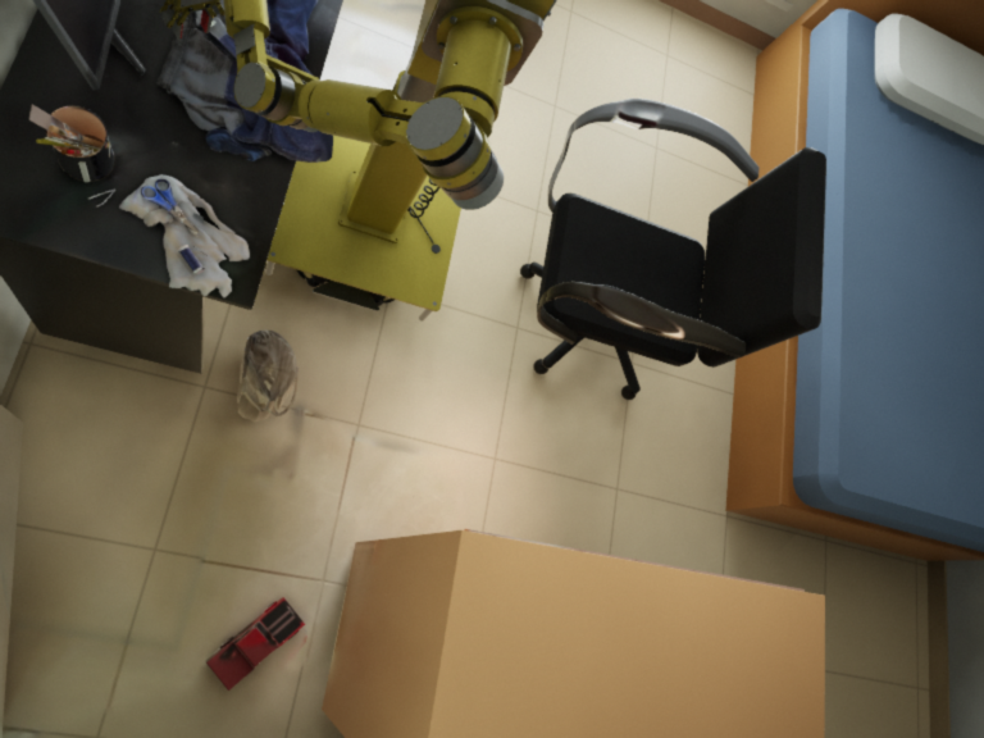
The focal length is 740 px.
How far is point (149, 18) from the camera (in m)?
1.533
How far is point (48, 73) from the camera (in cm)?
143.2
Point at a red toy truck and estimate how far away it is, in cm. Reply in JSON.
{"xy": [232, 655], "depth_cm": 192.4}
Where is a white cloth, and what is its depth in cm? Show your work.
Position in the image: (217, 237)
Opposite edges: (134, 192), (230, 285)
Size in pixels = sqrt((230 - 134)^2 + (285 - 192)^2) = 134 px
Real size: about 24.7 cm
Depth = focal length * real size / size in pixels = 740 * 24.7 / 134 = 136.4 cm
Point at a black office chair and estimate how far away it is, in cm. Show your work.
Position in the image: (610, 254)
Opposite edges: (550, 224), (822, 301)
Size in pixels = sqrt((822 - 550)^2 + (301 - 224)^2) = 283 px
Real size: about 76.6 cm
Depth = focal length * real size / size in pixels = 740 * 76.6 / 283 = 200.3 cm
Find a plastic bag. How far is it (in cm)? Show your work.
Position in the image: (270, 377)
Opposite edges: (239, 373), (298, 380)
Size in pixels = sqrt((298 - 239)^2 + (380 - 373)^2) = 59 px
Real size: about 14.6 cm
Depth = focal length * real size / size in pixels = 740 * 14.6 / 59 = 183.1 cm
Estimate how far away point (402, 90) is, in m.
1.544
